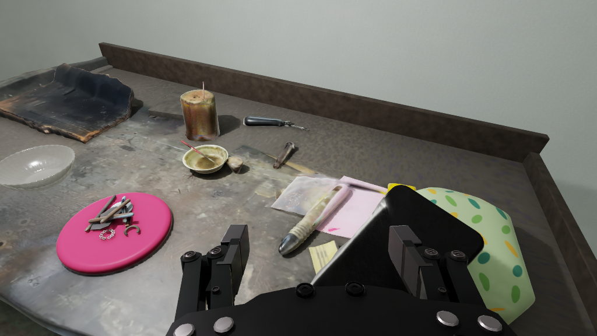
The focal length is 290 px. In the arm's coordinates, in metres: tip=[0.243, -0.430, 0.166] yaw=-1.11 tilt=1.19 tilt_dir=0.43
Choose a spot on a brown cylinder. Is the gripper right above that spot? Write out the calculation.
Brown cylinder: pixel (199, 128)
Spot straight below the gripper: below the picture
Gap right in the picture ≈ -0.176 m
Gap up in the picture ≈ 0.356 m
Picture right, in the arm's axes = (cos(yaw), sin(yaw)) = (cos(-1.11), sin(-1.11)) = (0.445, -0.896)
Picture up, in the arm's axes = (-sin(yaw), cos(yaw)) = (0.896, 0.445)
Move = gap right · picture right + gap up · picture up = -0.176 · (0.445, -0.896) + 0.356 · (0.896, 0.445) = (0.241, 0.316) m
New position = tip + move = (0.243, -0.430) + (0.241, 0.316) = (0.484, -0.114) m
Length of the move = √(0.241² + 0.316²) = 0.397 m
Lined up (within 0.02 m)? 0.397 ≥ 0.02, so no
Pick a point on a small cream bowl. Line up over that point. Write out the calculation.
Small cream bowl: pixel (191, 160)
Spot straight below the gripper: below the picture
Gap right in the picture ≈ -0.171 m
Gap up in the picture ≈ 0.283 m
Picture right, in the arm's axes = (cos(yaw), sin(yaw)) = (cos(-1.11), sin(-1.11)) = (0.445, -0.896)
Picture up, in the arm's axes = (-sin(yaw), cos(yaw)) = (0.896, 0.445)
Move = gap right · picture right + gap up · picture up = -0.171 · (0.445, -0.896) + 0.283 · (0.896, 0.445) = (0.177, 0.279) m
New position = tip + move = (0.243, -0.430) + (0.177, 0.279) = (0.420, -0.151) m
Length of the move = √(0.177² + 0.279²) = 0.330 m
Already lined up (within 0.02 m)? 0.330 ≥ 0.02, so no
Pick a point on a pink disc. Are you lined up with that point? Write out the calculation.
Pink disc: pixel (130, 247)
Spot straight below the gripper: below the picture
Gap right in the picture ≈ -0.193 m
Gap up in the picture ≈ 0.113 m
Picture right, in the arm's axes = (cos(yaw), sin(yaw)) = (cos(-1.11), sin(-1.11)) = (0.445, -0.896)
Picture up, in the arm's axes = (-sin(yaw), cos(yaw)) = (0.896, 0.445)
Move = gap right · picture right + gap up · picture up = -0.193 · (0.445, -0.896) + 0.113 · (0.896, 0.445) = (0.015, 0.223) m
New position = tip + move = (0.243, -0.430) + (0.015, 0.223) = (0.258, -0.207) m
Length of the move = √(0.015² + 0.223²) = 0.224 m
Lined up (within 0.02 m)? 0.224 ≥ 0.02, so no
